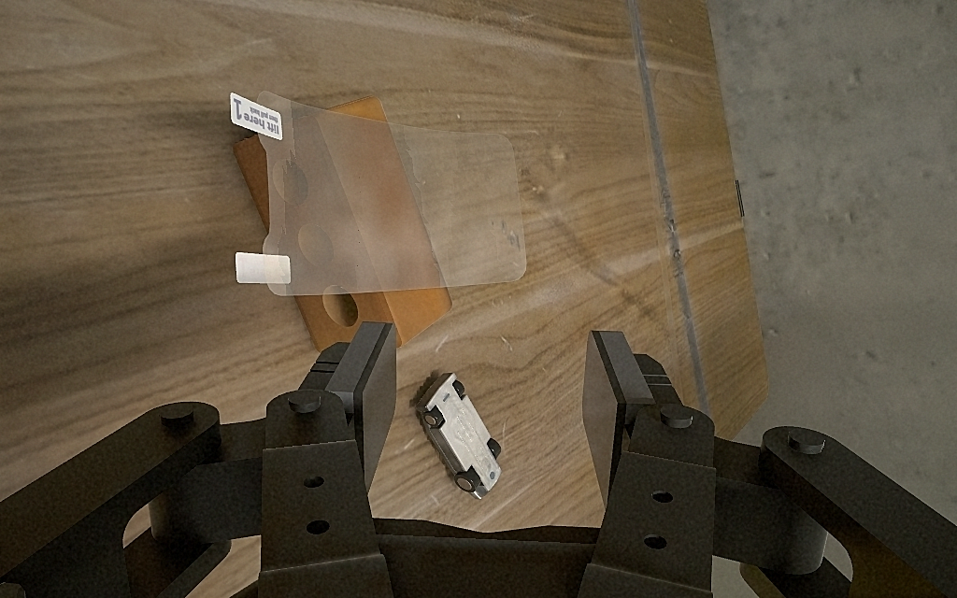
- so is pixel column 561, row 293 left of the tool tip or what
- No
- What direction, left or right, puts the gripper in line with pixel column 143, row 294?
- Left
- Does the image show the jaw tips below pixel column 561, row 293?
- Yes
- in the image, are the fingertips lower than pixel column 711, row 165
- Yes
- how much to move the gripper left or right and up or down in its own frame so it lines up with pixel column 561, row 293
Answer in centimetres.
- 4.6 centimetres to the right / 9.8 centimetres down
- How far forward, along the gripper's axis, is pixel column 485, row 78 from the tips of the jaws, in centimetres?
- Approximately 34.5 centimetres
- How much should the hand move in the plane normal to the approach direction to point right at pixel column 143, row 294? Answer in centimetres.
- 13.1 centimetres to the left / 2.1 centimetres down
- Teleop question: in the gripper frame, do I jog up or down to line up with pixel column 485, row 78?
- Up
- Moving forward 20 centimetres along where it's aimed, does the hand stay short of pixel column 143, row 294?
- No
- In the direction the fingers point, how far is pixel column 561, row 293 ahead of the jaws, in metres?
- Approximately 0.347 metres
